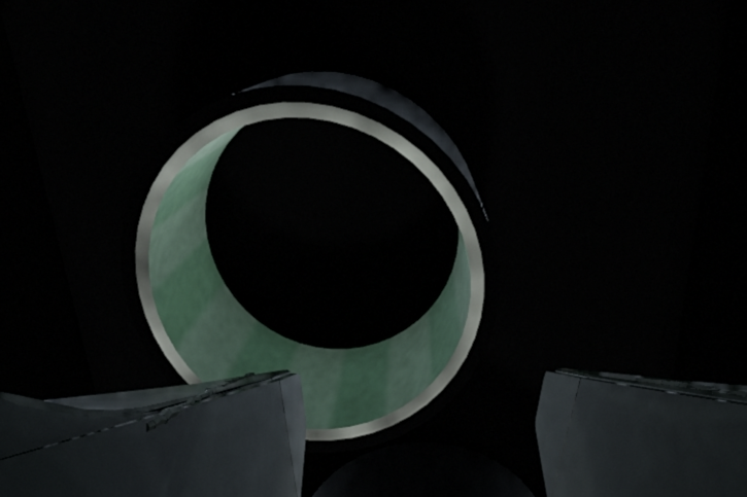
- Which is closest to the pincers, the black tape roll at (340, 407) or pixel (651, 20)?
- Relative to the fingertips, the closer of the black tape roll at (340, 407) and pixel (651, 20) is the black tape roll at (340, 407).
- the depth at pixel (87, 279)?
- The range from the camera to pixel (87, 279) is 22 cm.
- Relative to where the hand is now, is pixel (87, 279) left or right?
- To line up with pixel (87, 279), the gripper must shift left.
